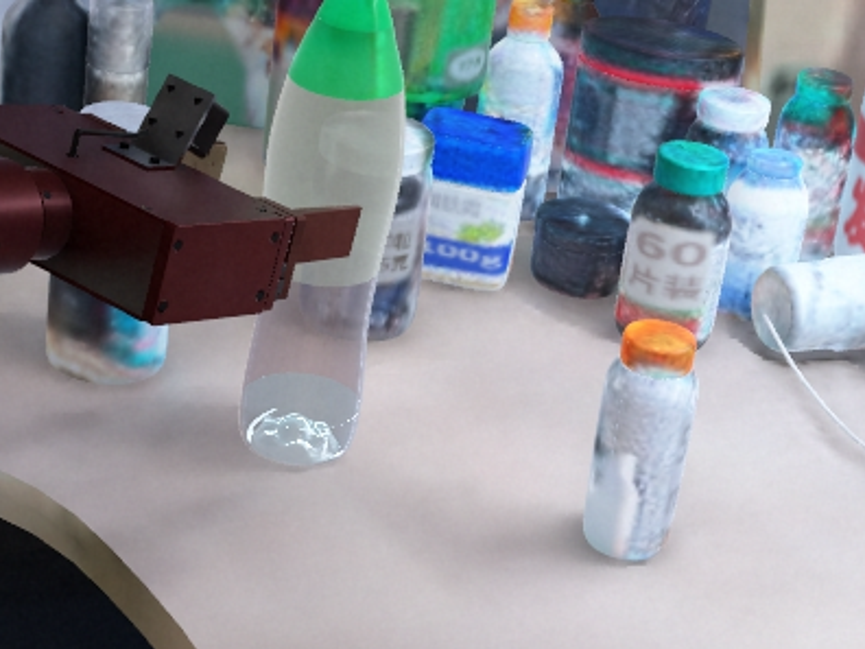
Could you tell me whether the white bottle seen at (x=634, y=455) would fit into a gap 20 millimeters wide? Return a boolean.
False
